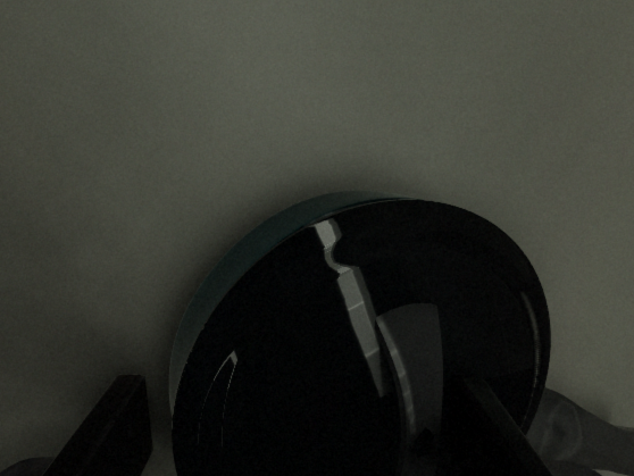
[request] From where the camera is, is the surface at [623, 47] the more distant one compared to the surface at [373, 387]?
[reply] Yep
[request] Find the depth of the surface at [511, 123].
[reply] Approx. 5.7 inches
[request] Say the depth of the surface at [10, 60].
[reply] Approx. 3.7 inches
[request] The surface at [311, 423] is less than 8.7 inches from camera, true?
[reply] Yep
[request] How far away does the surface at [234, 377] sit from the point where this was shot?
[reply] Approx. 3.7 inches
